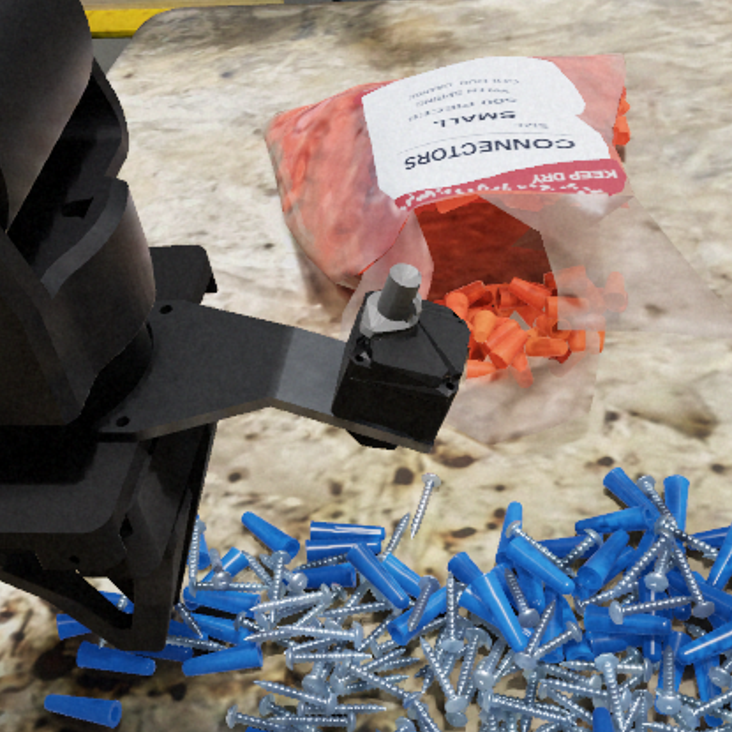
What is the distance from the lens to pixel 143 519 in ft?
1.012

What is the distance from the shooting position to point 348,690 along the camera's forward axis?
1.512 feet

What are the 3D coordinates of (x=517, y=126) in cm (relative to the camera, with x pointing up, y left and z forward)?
(10.4, -6.5, 59.1)

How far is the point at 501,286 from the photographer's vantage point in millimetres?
601

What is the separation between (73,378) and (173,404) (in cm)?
3.3

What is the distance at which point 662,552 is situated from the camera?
47.0 centimetres

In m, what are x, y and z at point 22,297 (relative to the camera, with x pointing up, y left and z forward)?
(0.014, 0.069, 0.267)

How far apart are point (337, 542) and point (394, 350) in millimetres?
215

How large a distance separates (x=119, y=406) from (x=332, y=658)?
7.09 inches

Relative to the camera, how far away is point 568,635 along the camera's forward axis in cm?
45.6

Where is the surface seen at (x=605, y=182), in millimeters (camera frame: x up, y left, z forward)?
(74, -96, 554)

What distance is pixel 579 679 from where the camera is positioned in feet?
1.478

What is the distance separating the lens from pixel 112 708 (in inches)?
18.22

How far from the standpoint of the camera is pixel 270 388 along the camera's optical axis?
1.022 ft

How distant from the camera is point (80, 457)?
1.015 ft

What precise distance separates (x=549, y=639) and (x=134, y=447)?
203 millimetres
